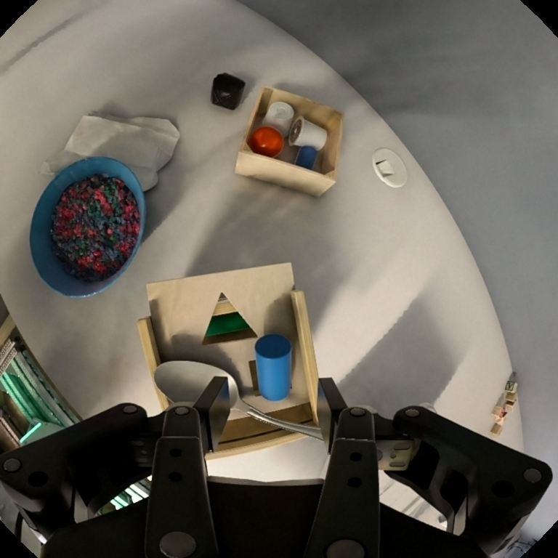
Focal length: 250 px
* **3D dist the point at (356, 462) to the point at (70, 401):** 433 mm
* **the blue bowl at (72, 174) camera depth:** 238 mm
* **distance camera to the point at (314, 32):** 344 mm
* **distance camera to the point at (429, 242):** 425 mm
